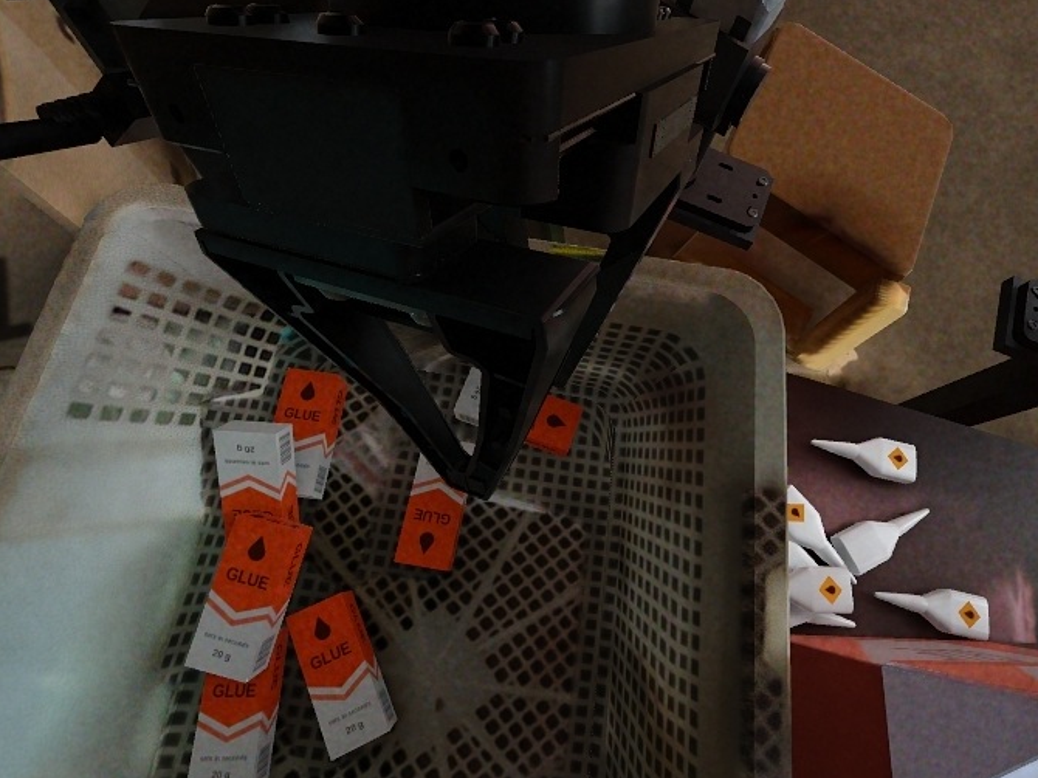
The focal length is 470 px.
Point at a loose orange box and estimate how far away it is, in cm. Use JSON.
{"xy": [313, 394], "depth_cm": 35.0}
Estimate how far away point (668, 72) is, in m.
0.081
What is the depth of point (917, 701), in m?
0.223
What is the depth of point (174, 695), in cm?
30.6
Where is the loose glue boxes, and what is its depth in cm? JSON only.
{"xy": [361, 710], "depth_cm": 30.1}
